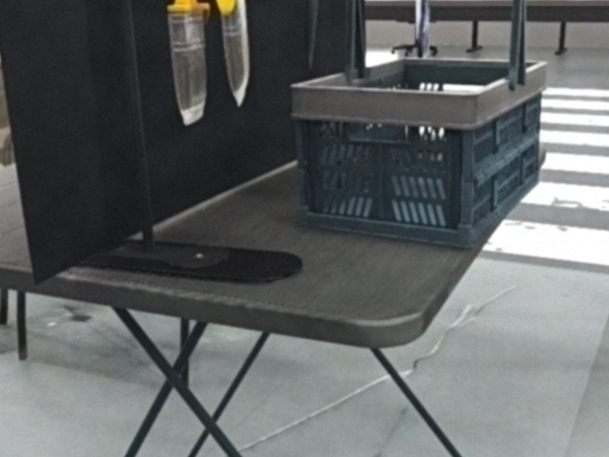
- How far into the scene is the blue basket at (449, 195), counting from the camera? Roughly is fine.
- 0.75 meters.
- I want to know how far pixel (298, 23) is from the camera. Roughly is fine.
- 1.12 meters.
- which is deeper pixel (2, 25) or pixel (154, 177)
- Pixel (154, 177).
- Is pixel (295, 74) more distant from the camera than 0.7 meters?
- Yes.
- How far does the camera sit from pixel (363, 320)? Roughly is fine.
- 0.61 meters.
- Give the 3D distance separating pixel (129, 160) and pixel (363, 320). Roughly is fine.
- 0.33 meters.
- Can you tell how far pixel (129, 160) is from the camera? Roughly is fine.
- 0.81 meters.
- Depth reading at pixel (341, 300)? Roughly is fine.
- 0.65 meters.
